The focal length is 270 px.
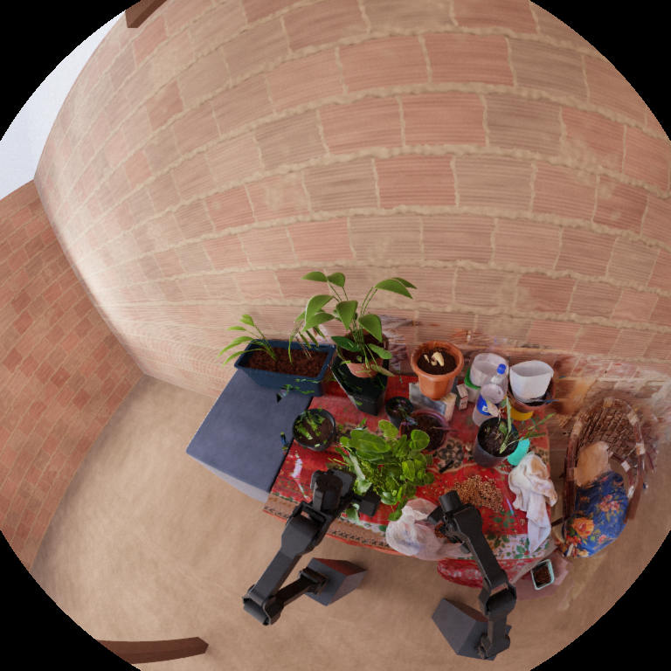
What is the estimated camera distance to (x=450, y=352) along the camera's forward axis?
0.89 metres

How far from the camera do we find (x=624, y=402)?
2.406 ft

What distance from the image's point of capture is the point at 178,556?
1.24 metres

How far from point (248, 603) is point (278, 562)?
0.524 feet

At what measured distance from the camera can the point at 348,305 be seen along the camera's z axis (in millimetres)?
749

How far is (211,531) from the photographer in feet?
4.62

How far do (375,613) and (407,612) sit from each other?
0.18m

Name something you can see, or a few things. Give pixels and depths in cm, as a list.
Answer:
- leafy plant (397, 455): 67.3 cm
- stained white cloth (531, 473): 68.2 cm
- wicker chair (568, 503): 67.1 cm
- white container (525, 387): 82.7 cm
- blue floral cushion (591, 496): 70.0 cm
- potted plant (373, 346): 95.4 cm

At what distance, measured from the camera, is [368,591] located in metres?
1.01

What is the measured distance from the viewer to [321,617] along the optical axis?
916 millimetres

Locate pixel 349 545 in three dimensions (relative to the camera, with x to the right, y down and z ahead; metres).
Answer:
(0.082, 1.271, 1.267)

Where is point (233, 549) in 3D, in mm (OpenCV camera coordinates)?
(-687, 1443, 1306)

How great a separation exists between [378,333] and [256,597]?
28.04 inches

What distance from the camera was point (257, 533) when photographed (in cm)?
139.3

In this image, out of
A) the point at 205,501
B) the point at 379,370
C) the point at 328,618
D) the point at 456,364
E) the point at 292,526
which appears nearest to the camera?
the point at 292,526

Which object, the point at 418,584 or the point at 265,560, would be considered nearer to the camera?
the point at 418,584

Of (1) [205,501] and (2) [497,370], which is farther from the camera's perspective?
(1) [205,501]

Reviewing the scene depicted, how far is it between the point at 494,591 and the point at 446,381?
55.13 inches
